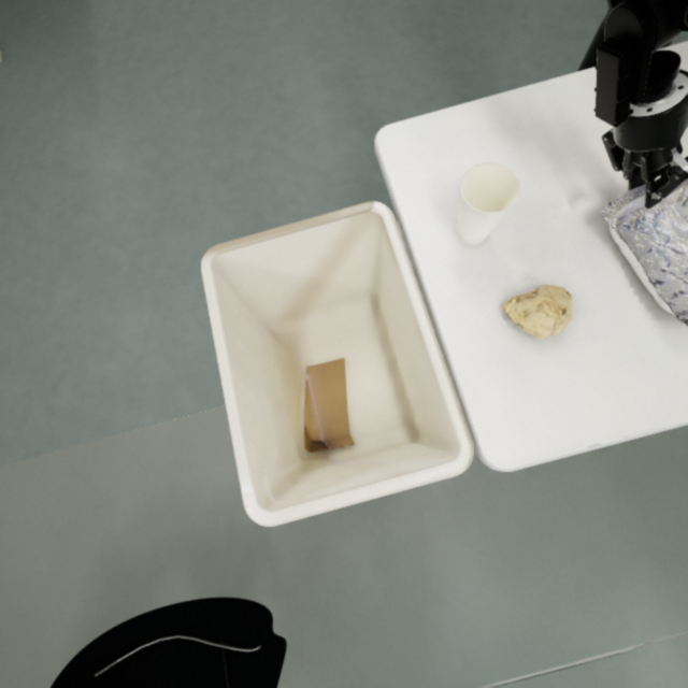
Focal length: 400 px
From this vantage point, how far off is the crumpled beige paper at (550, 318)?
about 541 millimetres
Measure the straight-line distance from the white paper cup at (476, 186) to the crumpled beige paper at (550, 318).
about 214 millimetres
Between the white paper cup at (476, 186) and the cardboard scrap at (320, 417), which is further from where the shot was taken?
the cardboard scrap
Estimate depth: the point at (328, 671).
about 1135 millimetres
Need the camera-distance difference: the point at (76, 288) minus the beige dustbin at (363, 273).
about 702 millimetres
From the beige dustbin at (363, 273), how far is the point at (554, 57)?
about 1523 millimetres
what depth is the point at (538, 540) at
about 1177 millimetres
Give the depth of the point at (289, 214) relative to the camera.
about 1536 millimetres
